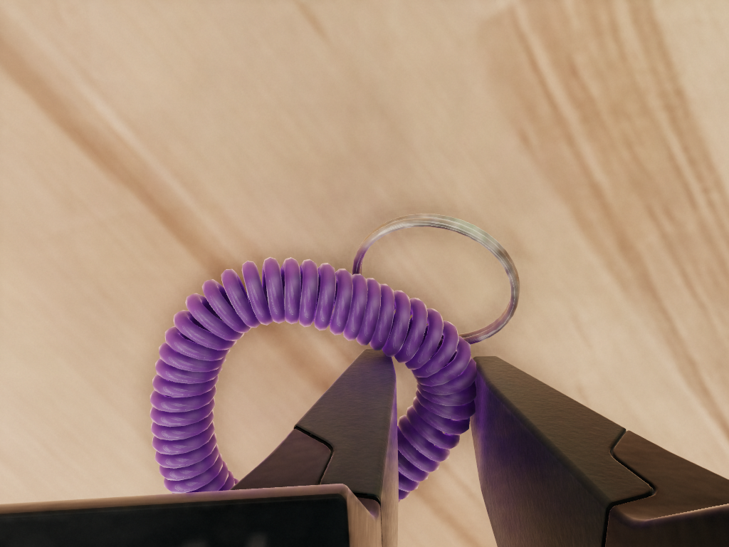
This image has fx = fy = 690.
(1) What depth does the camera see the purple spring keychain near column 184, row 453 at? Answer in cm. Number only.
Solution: 10.5
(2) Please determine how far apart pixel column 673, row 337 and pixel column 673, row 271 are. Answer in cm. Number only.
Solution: 1.4
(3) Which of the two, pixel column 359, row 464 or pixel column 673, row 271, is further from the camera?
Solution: pixel column 673, row 271
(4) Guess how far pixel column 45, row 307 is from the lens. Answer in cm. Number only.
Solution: 13.0
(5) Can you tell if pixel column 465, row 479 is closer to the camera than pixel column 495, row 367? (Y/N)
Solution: N.
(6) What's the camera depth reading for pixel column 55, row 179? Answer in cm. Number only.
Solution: 12.2
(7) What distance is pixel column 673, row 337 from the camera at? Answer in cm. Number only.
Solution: 13.5
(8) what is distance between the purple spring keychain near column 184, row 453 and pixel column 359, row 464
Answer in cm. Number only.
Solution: 4.8
